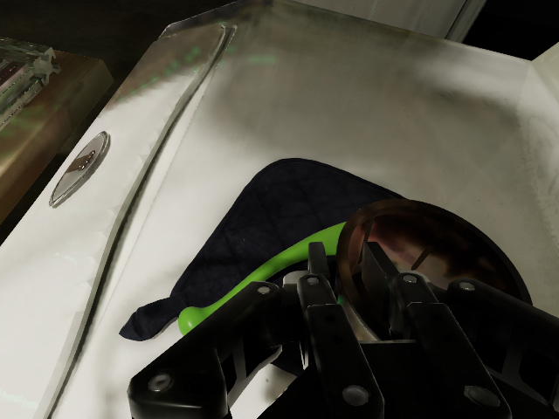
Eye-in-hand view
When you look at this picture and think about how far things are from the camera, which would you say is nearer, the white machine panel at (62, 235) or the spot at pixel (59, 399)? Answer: the spot at pixel (59, 399)
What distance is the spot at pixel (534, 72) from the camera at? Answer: 482 millimetres
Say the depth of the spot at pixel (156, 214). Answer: 236 millimetres
